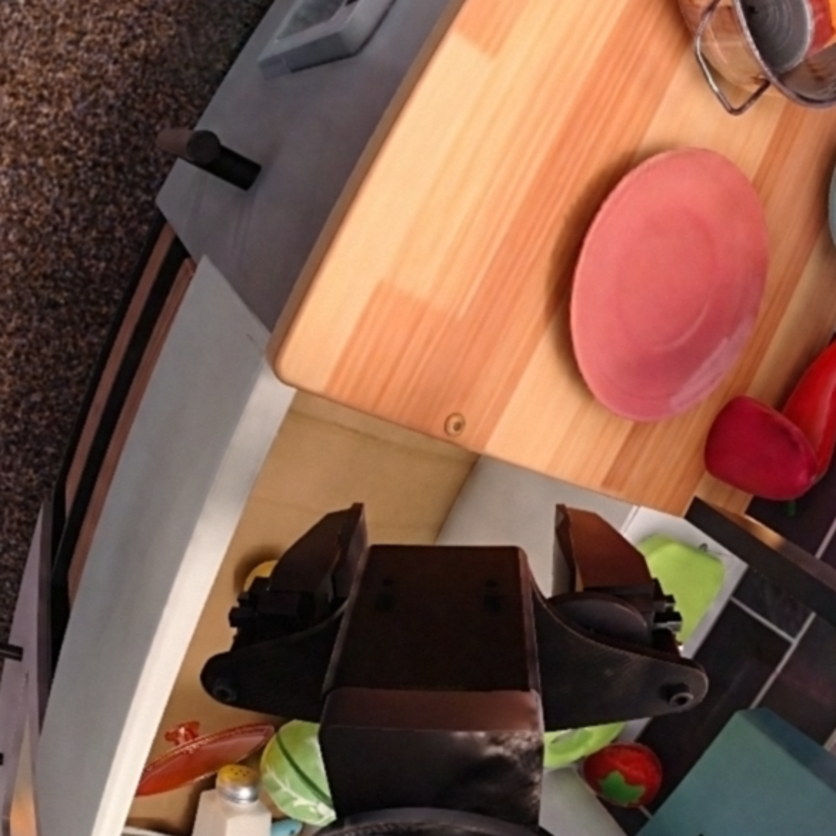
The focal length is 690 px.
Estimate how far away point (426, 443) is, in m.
0.328
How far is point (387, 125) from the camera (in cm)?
17.4
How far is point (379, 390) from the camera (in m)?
0.195
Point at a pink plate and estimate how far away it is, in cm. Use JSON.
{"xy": [666, 247], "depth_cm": 23.0}
